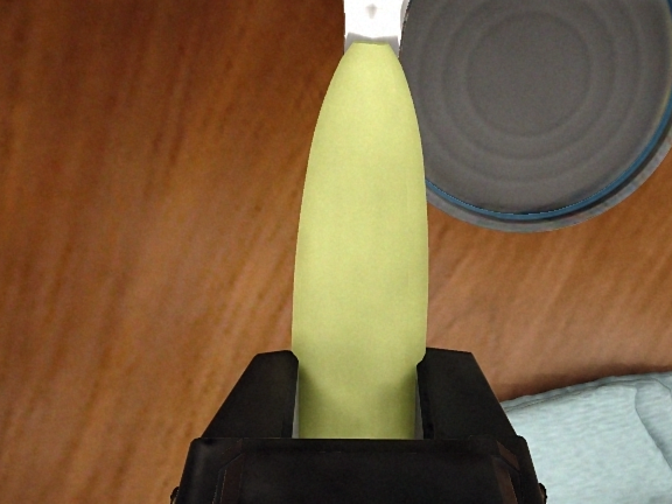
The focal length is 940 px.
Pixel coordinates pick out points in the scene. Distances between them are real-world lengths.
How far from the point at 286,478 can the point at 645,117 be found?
138 millimetres

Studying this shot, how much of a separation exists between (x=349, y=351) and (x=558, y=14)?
8.6cm

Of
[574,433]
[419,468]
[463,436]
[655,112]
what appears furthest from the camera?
[574,433]

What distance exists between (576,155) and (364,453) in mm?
125

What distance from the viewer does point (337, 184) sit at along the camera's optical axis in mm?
144

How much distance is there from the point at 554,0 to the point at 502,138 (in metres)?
0.030

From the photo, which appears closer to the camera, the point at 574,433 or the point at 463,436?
the point at 463,436

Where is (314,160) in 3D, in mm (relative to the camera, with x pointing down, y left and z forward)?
(-14, 3, 146)

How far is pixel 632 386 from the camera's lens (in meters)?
0.275

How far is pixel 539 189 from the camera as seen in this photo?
20.4cm

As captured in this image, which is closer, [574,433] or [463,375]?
[463,375]

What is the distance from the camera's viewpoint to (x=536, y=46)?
193 millimetres

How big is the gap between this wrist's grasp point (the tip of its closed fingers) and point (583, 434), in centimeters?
13.2

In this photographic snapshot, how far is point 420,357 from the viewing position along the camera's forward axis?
15.6 cm

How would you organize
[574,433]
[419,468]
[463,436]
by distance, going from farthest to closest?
[574,433] > [463,436] > [419,468]

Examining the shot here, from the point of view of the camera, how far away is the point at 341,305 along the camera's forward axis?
15.0 centimetres

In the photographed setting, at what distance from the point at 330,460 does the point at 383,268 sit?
0.057 meters

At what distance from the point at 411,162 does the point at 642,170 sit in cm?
7.7

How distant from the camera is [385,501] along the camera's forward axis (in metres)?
0.087

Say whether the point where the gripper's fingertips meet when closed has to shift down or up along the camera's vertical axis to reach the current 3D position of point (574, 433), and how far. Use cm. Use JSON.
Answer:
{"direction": "down", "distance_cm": 2.5}

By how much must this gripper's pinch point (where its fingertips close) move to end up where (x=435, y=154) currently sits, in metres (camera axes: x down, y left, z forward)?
(-0.049, -0.018, 0.031)

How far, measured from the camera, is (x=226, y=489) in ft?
0.298

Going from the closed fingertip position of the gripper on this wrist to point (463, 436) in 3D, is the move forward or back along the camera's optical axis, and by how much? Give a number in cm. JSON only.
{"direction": "back", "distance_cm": 3.5}

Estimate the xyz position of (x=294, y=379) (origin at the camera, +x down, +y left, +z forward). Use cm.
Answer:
(2.1, 0.7, 15.2)

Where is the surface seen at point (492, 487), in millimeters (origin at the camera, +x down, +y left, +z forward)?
(22, -15, 89)

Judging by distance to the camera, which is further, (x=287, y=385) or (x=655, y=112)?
(x=655, y=112)

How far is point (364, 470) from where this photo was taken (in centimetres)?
9.1
